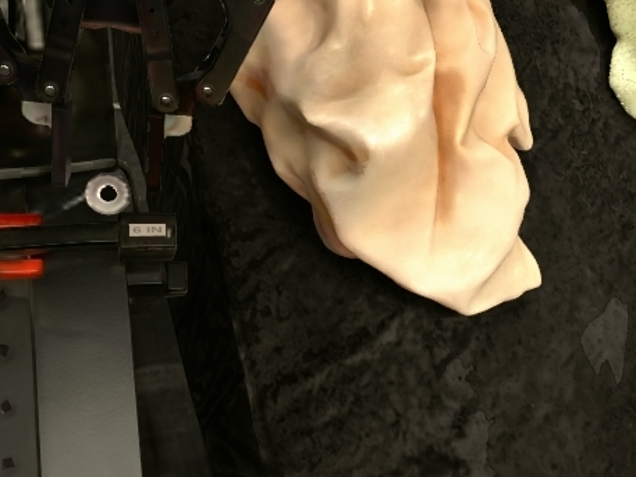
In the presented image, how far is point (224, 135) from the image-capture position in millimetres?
443

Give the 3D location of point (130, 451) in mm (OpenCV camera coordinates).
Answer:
(-90, 103, 368)

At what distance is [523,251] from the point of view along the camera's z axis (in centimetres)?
44.6

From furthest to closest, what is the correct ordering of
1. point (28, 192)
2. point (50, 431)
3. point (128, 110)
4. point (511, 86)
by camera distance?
point (128, 110)
point (511, 86)
point (28, 192)
point (50, 431)

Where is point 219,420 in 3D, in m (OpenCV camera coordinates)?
(-0.070, 0.130, 0.543)

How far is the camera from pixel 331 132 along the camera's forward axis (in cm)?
37.5

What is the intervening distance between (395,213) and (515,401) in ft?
0.467

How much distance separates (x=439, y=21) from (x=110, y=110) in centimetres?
17.9

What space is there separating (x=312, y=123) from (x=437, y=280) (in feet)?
0.356

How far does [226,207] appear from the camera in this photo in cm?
43.2

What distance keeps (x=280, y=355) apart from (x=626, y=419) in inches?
8.66

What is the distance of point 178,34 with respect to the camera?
0.452 metres

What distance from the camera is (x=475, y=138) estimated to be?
0.412 m

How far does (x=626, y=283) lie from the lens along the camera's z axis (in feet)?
1.586

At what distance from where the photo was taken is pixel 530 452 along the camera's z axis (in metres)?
0.439

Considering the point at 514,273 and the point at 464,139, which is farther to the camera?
the point at 514,273

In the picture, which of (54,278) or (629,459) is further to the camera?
(629,459)
